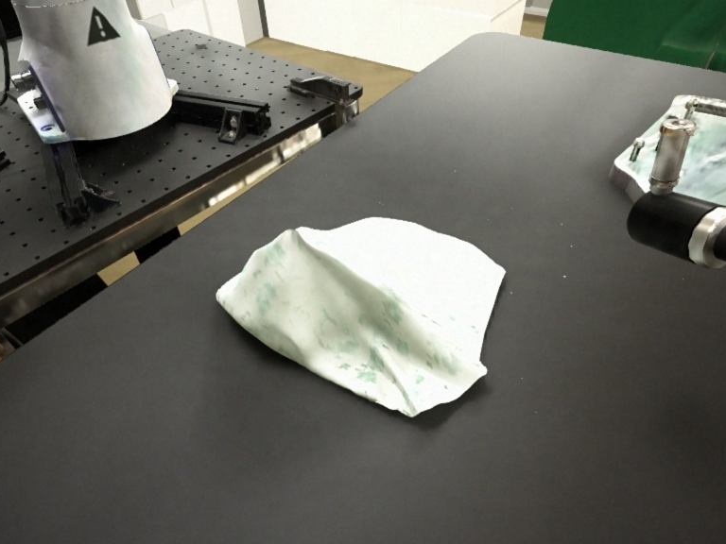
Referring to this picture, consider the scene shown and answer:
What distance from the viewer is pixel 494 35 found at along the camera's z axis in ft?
2.971

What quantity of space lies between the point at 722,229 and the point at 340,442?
261 mm

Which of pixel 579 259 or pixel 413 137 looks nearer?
pixel 579 259

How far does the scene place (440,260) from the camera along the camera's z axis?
429 millimetres

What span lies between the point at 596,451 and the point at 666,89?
61.2 cm

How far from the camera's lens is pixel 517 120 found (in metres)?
0.681

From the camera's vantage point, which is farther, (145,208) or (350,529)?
(145,208)

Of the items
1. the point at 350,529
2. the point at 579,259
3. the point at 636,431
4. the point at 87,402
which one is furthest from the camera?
the point at 579,259

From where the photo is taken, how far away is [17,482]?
33.7cm

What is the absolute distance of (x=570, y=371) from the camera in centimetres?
39.5

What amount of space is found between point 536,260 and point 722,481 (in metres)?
0.223

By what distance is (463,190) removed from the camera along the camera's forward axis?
57.0cm

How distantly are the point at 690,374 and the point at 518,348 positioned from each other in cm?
12.7

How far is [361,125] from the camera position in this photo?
0.686 m

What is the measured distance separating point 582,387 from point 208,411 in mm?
286

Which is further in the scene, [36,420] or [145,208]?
[145,208]

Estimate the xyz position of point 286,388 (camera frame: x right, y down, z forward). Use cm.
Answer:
(-6.0, 9.2, 38.8)

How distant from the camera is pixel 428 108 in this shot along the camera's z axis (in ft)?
2.345

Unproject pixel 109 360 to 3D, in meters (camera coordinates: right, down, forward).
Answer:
(-0.215, 0.075, 0.410)

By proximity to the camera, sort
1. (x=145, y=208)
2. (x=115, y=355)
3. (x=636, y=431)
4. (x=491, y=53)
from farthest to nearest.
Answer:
(x=491, y=53) → (x=145, y=208) → (x=115, y=355) → (x=636, y=431)

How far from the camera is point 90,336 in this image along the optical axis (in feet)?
1.407

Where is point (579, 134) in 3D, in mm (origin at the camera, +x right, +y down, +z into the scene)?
(277, -177, 650)

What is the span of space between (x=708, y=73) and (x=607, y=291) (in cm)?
53.4
